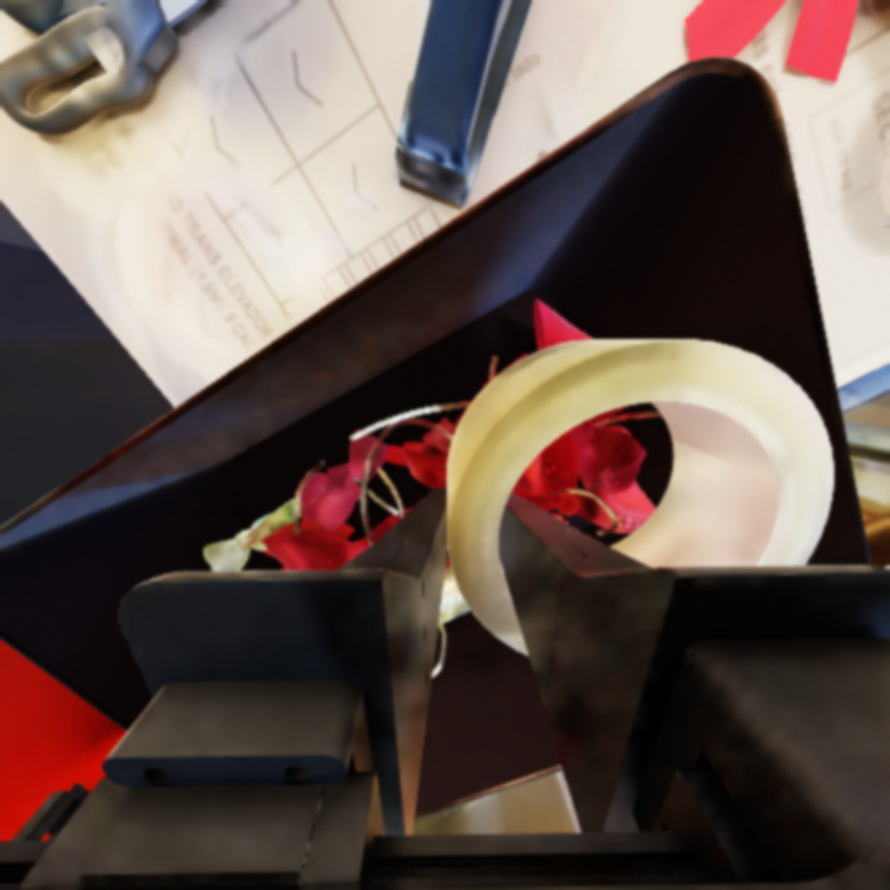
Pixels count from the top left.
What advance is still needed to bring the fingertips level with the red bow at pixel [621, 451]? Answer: 5.8 centimetres
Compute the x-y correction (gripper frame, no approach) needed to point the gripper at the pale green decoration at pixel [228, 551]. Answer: left by 13.2 centimetres and down by 6.4 centimetres
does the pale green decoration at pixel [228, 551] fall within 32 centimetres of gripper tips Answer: yes
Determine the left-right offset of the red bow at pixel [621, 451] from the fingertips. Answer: right by 8.5 centimetres
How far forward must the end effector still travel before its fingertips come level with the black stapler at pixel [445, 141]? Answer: 6.5 centimetres
